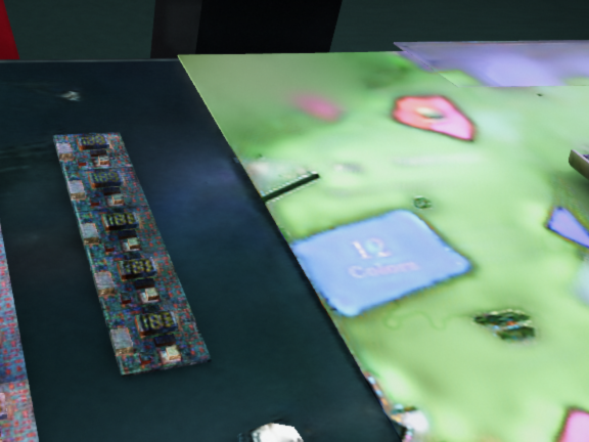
Of the spot at <139, 182> and the spot at <433, 91>, the more distant from the viewpoint is the spot at <433, 91>.
The z-distance from the camera to the spot at <290, 138> is 37.1 cm.
The distance between the lens and the spot at <425, 212> is 34.3 cm.
From the viewpoint of this photo, the spot at <329, 245> is 30.9 cm away.
The depth of the spot at <310, 186> is 34.0 cm.
As the crow flies, the spot at <329, 245> to the spot at <310, 186> is 4.1 cm.
The spot at <476, 235> is at a depth of 33.7 cm.
